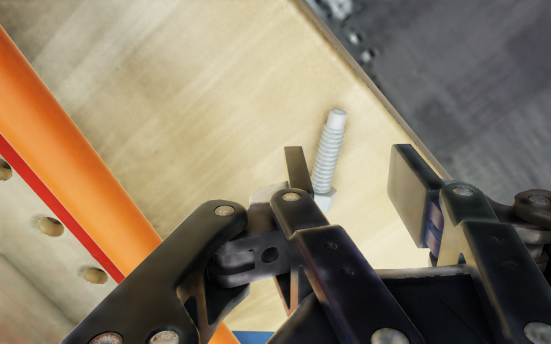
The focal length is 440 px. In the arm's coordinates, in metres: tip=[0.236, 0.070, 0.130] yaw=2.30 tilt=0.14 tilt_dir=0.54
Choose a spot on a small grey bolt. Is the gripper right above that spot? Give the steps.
Small grey bolt: at (336, 138)
Going straight down, the gripper lands at: (330, 116)
Gap right in the image ~ 0.003 m
Gap up in the image ~ -0.010 m
Image right, in the arm's axes = (cos(yaw), sin(yaw)) = (cos(2.30), sin(2.30)) = (-0.666, 0.746)
Image up, in the arm's axes = (-sin(yaw), cos(yaw)) = (-0.746, -0.666)
Move = gap right * image right + gap up * image up = 0.003 * (-0.666, 0.746) + (-0.010) * (-0.746, -0.666) = (0.005, 0.009) m
New position = tip + move = (0.236, 0.070) + (0.005, 0.009) = (0.241, 0.079) m
Distance to move = sqrt(0.005**2 + 0.009**2) = 0.010 m
Lined up (within 0.02 m)? 0.010 < 0.02, so yes
